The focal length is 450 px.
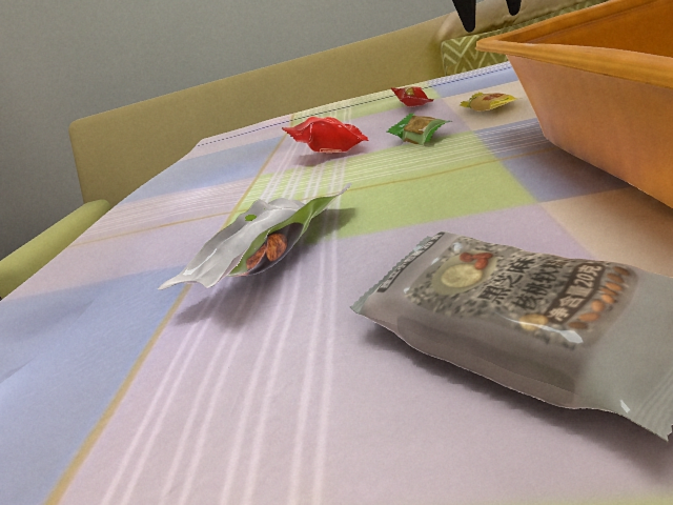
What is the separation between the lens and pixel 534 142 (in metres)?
0.273

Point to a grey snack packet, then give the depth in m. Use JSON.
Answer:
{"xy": [489, 288], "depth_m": 0.117}

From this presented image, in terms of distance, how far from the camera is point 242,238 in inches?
7.70

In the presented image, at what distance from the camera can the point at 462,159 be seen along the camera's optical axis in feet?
0.914

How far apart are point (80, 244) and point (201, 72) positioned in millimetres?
1760

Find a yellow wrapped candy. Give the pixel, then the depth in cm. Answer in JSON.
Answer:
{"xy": [481, 103], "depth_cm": 35.7}

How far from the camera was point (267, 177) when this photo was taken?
35.0 cm

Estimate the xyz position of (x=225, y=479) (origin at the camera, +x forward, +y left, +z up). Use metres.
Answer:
(0.110, 0.027, -0.055)

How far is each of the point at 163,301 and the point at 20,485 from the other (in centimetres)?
9.2

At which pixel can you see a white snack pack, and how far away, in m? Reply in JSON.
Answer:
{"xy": [251, 229], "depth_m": 0.196}

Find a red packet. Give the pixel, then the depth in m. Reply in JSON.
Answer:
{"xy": [329, 129], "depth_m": 0.343}

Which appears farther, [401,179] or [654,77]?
[401,179]

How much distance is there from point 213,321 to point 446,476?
0.359ft

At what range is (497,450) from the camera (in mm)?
100

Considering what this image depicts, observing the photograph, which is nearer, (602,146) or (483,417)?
(483,417)

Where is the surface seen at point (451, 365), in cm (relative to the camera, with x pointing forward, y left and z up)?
(12.9, -3.3, -3.2)

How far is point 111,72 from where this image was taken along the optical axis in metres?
1.882

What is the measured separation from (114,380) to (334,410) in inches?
3.35

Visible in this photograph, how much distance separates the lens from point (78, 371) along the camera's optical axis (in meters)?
0.168

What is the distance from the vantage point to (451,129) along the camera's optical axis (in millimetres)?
340

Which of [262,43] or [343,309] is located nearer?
[343,309]

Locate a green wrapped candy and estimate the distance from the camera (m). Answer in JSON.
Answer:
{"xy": [416, 126], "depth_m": 0.327}
